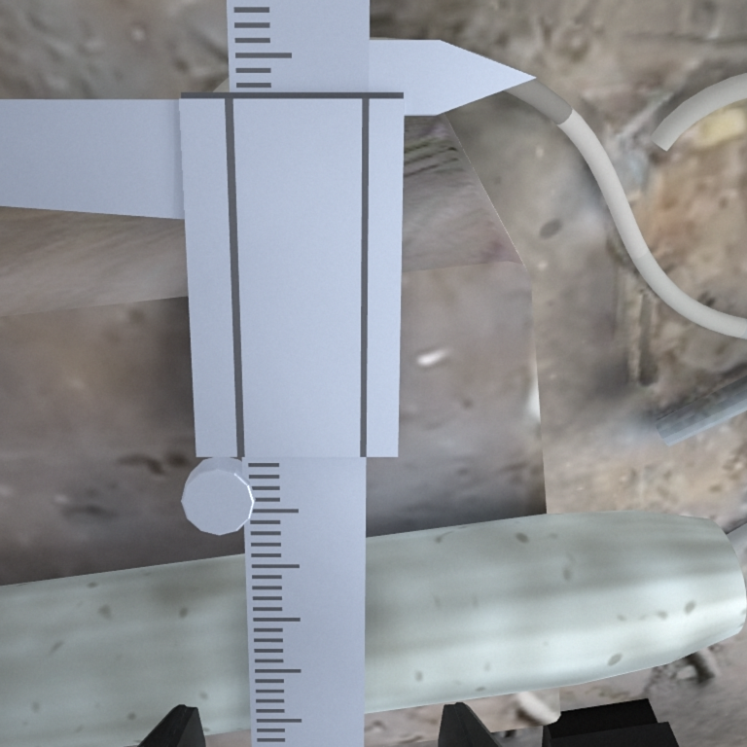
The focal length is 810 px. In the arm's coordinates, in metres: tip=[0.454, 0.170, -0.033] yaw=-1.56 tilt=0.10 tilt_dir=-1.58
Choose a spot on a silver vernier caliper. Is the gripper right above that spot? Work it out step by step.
Silver vernier caliper: at (318, 105)
Where the gripper would land: (305, 527)
Error right in the picture ≈ 0.005 m
Error up in the picture ≈ 0.061 m
Picture right, in the arm's axes = (cos(yaw), sin(yaw)) = (cos(-1.56), sin(-1.56)) = (0.011, -1.000)
Picture up, in the arm's axes = (-sin(yaw), cos(yaw)) = (1.000, 0.011)
Move = error right × picture right + error up × picture up = 0.005 × (0.011, -1.000) + 0.061 × (1.000, 0.011) = (0.061, -0.004) m
Goal = tip + move = (0.454, 0.170) + (0.061, -0.004) = (0.515, 0.166) m
Distance to move = √(0.061² + (-0.004)²) = 0.061 m
Lined up (within 0.02 m)? 0.061 ≥ 0.02, so no
